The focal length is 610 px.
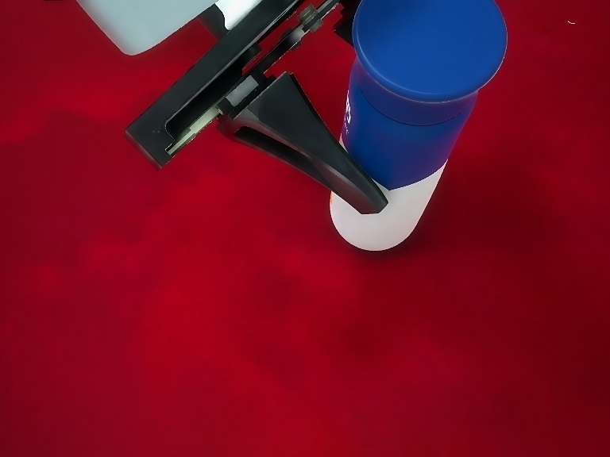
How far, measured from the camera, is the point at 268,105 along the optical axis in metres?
0.222

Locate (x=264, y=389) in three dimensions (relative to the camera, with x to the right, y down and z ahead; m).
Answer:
(-0.022, 0.087, 0.328)

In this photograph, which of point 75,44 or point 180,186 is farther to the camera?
point 75,44

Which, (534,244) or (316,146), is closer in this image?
(316,146)

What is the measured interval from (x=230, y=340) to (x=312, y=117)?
0.505 feet

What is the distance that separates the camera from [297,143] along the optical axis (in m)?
0.233

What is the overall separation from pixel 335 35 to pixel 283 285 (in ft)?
0.573

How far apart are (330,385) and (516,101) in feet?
0.692

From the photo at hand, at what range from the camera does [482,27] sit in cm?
19.1

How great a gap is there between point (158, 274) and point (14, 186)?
11.0 centimetres

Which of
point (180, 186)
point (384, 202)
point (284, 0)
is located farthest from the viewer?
point (180, 186)

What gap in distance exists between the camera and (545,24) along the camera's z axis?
0.404 meters

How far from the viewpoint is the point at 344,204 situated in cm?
29.7

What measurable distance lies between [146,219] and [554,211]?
0.789 ft

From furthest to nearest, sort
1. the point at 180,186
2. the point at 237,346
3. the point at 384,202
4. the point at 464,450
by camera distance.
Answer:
the point at 180,186 > the point at 237,346 > the point at 464,450 > the point at 384,202

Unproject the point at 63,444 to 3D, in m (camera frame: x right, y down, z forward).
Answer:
(-0.127, 0.114, 0.322)

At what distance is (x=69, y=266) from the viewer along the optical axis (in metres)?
0.357

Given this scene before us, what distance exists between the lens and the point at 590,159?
0.368 metres

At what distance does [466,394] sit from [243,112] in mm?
197

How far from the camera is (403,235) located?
1.060ft

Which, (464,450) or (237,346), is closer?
(464,450)

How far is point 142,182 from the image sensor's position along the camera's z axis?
37.4 cm

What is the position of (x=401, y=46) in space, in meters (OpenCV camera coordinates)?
(0.030, -0.056, 0.189)
